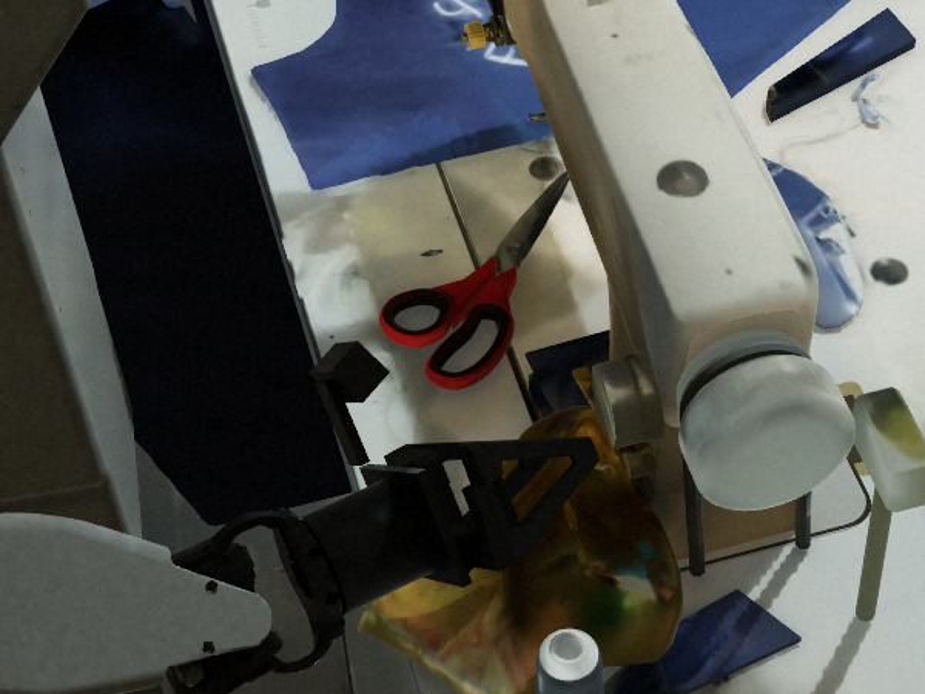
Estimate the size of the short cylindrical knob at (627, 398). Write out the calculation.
Real size ≈ 4.8 cm
Edges: (617, 359), (638, 442)
Size in the image = √((638 − 617)² + (442 − 359)²) = 86 px
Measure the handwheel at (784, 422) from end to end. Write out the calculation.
Real size ≈ 9.0 cm
Edges: (689, 470), (841, 394)
Size in the image = √((841 − 689)² + (470 − 394)²) = 170 px
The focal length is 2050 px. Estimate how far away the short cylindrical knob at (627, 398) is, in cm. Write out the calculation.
Distance from the camera = focal length × real size ÷ size in the image = 2050 × 4.8 ÷ 86 = 114.4 cm
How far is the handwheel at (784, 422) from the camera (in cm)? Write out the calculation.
Distance from the camera = focal length × real size ÷ size in the image = 2050 × 9.0 ÷ 170 = 108.5 cm
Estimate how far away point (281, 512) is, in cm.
107.0
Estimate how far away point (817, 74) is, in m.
1.518
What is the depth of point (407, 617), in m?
1.209
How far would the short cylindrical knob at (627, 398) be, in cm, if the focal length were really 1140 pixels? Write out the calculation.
Distance from the camera = focal length × real size ÷ size in the image = 1140 × 4.8 ÷ 86 = 63.6 cm
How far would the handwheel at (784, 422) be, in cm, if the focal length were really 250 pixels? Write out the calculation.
Distance from the camera = focal length × real size ÷ size in the image = 250 × 9.0 ÷ 170 = 13.2 cm
